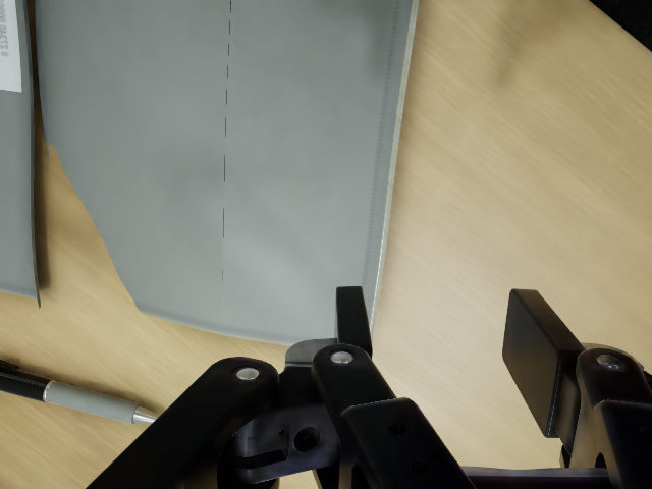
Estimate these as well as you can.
### Which is closest to the camera between the spot at (288, 355) and the spot at (632, 252)? Answer in a sentence.
Looking at the spot at (288, 355) and the spot at (632, 252), the camera sits closer to the spot at (288, 355).

### Need depth of the spot at (471, 63) from the camera. Answer in a sentence.
The distance between the lens and the spot at (471, 63) is 0.25 metres.

### How do the spot at (523, 402) and the spot at (447, 90) compare, which is closer to the camera? Answer in a sentence.
In the comparison between the spot at (523, 402) and the spot at (447, 90), the closer to the camera is the spot at (447, 90).

### Estimate the distance between the camera and the spot at (0, 154). Answer in a sentence.
The range from the camera to the spot at (0, 154) is 0.30 metres.

### What's the range from the camera to the spot at (446, 285)? Answer in a sentence.
The range from the camera to the spot at (446, 285) is 0.29 metres.

### How much distance lies between the spot at (471, 63) and the spot at (288, 355), point to point? Answer in a sentence.
distance from the spot at (471, 63) to the spot at (288, 355) is roughly 0.17 metres

